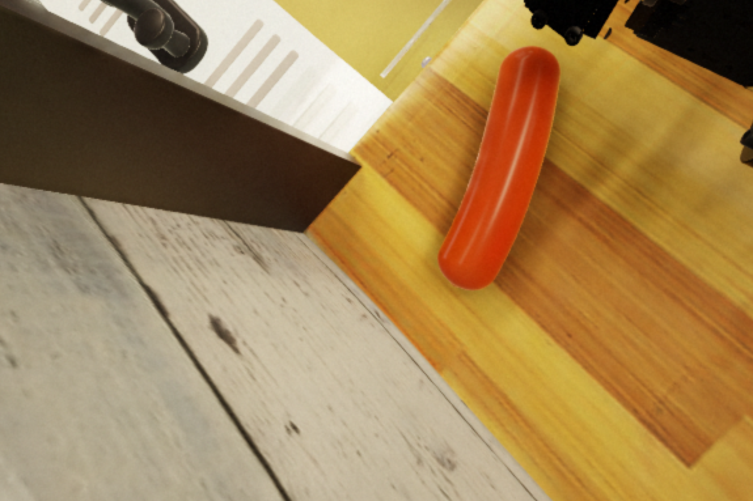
breadth of the red sausage: 2.6 centimeters
distance from camera to the red sausage: 17.2 centimeters
true length of the red sausage: 10.7 centimeters
